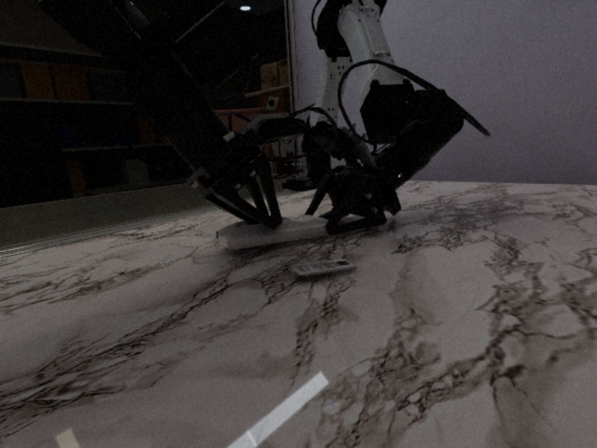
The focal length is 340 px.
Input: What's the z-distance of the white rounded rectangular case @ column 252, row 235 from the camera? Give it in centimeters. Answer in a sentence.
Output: From the lens, the white rounded rectangular case @ column 252, row 235 is about 37.0 centimeters away.
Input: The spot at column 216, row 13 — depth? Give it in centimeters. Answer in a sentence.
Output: Seen from the camera, the spot at column 216, row 13 lies at a depth of 30.8 centimeters.
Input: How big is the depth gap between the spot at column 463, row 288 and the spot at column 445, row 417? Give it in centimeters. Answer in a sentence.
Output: From the camera, the spot at column 463, row 288 is more distant than the spot at column 445, row 417 by 11.4 centimeters.
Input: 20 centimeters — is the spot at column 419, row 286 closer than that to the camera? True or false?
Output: false
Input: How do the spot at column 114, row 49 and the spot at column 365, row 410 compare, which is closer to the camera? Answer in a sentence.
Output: When the spot at column 114, row 49 and the spot at column 365, row 410 are compared by distance to the camera, the closer is the spot at column 365, row 410.
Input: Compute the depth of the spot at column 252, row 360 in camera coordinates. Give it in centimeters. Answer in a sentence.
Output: From the lens, the spot at column 252, row 360 is about 18.7 centimeters away.
